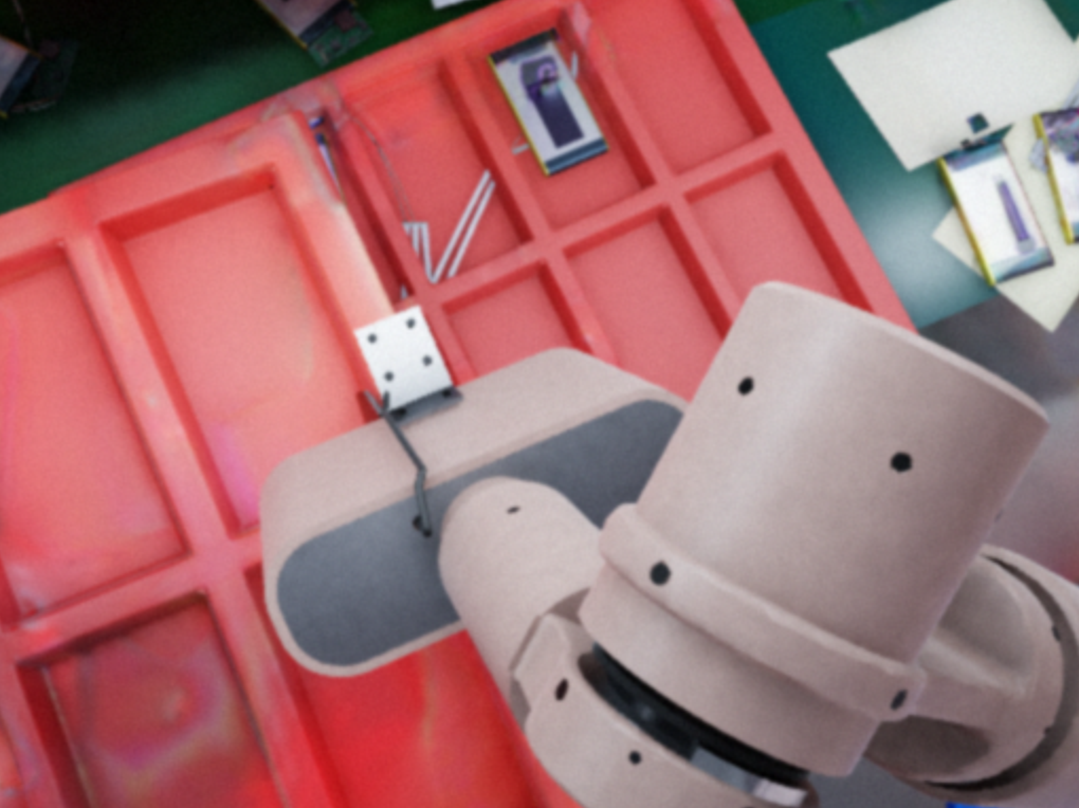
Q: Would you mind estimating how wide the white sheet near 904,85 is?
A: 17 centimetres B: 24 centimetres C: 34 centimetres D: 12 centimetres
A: D
